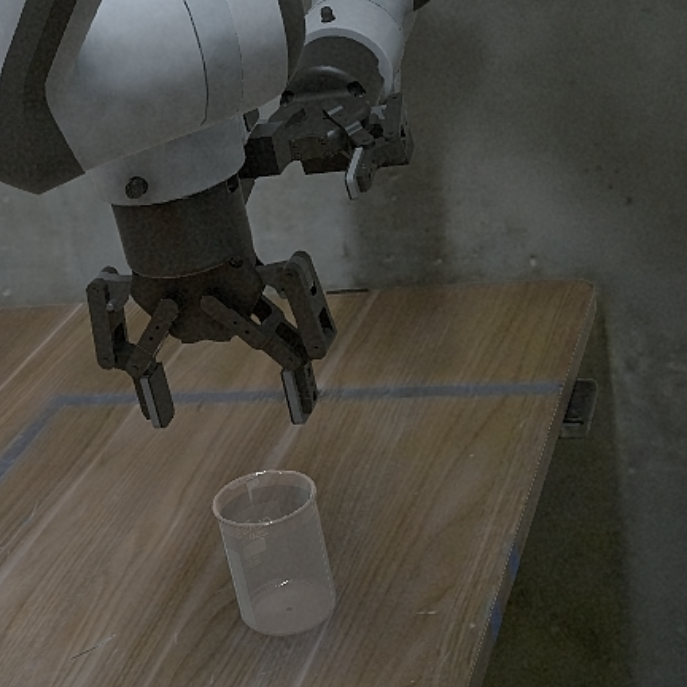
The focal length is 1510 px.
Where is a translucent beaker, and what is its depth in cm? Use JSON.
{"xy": [271, 570], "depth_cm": 102.5}
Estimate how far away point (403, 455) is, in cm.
123.7
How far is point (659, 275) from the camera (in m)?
1.429
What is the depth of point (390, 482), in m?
1.203
